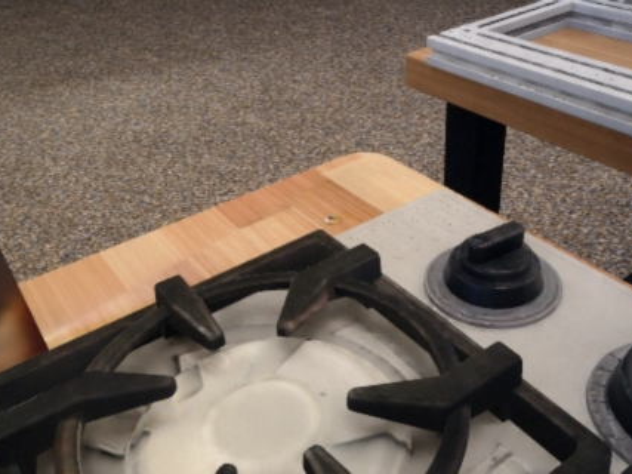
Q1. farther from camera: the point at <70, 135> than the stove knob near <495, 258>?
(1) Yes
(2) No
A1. (1) Yes

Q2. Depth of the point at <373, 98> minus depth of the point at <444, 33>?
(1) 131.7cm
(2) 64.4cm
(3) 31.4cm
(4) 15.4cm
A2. (1) 131.7cm

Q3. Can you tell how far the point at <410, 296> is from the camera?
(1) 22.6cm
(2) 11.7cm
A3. (1) 22.6cm

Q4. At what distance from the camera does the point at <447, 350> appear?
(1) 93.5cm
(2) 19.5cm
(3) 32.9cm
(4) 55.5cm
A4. (2) 19.5cm

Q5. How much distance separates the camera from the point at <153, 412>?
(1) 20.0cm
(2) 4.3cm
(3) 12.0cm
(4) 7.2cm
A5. (1) 20.0cm

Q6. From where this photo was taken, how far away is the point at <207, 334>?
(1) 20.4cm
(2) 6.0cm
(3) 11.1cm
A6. (1) 20.4cm

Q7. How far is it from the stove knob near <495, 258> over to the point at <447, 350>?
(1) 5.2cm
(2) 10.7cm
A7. (1) 5.2cm

